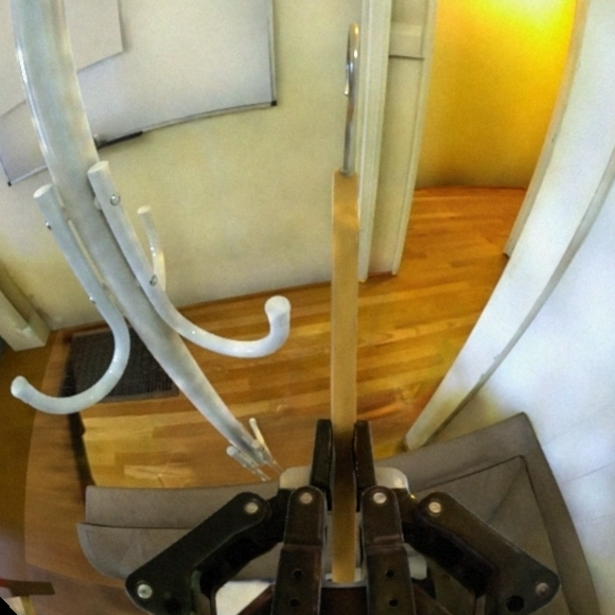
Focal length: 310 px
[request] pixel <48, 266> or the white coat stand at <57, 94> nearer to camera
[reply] white coat stand at <57, 94>
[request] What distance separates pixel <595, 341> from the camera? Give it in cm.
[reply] 28.2
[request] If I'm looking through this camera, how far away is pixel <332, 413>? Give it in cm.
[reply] 13.0
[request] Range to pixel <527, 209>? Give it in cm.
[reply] 145.0
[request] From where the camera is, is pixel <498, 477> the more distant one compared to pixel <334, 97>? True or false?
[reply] false
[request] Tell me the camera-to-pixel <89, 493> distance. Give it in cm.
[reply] 39.2
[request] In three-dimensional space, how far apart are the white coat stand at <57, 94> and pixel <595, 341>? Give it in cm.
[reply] 58.3
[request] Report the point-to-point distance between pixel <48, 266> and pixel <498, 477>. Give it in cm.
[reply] 189.1
